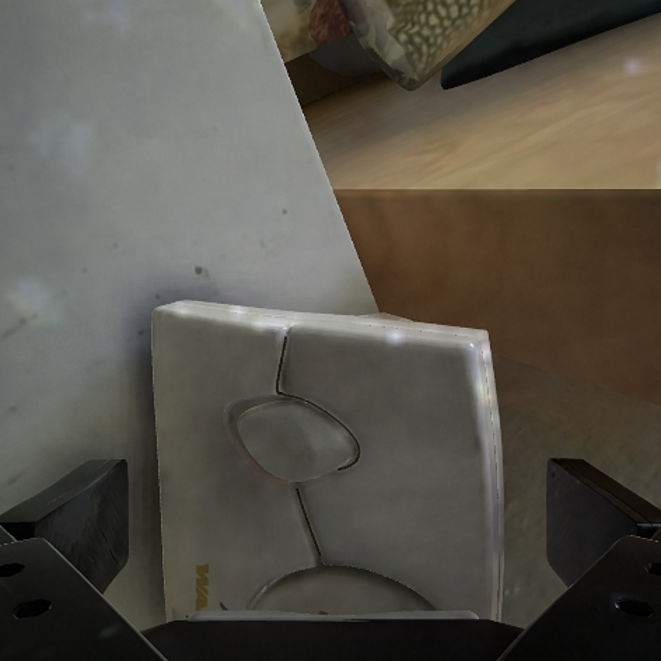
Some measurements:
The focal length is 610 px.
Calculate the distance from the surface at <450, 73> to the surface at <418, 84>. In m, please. 0.12
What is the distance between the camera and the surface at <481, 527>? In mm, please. 106
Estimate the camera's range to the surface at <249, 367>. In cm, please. 12
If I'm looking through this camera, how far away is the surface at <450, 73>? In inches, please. 13
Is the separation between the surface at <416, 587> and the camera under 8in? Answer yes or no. Yes.
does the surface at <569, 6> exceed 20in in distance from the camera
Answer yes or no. No.
